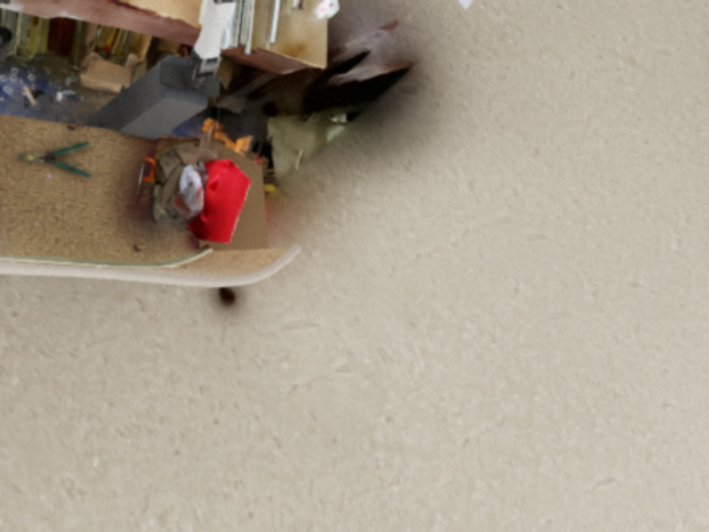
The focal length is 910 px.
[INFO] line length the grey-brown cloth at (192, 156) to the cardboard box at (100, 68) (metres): 0.5
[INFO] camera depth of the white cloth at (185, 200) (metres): 3.1
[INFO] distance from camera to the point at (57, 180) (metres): 3.0
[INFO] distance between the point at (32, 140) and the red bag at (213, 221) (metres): 0.7
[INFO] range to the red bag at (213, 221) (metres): 3.2
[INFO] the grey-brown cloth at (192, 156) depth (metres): 3.2
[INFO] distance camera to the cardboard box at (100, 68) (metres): 3.3
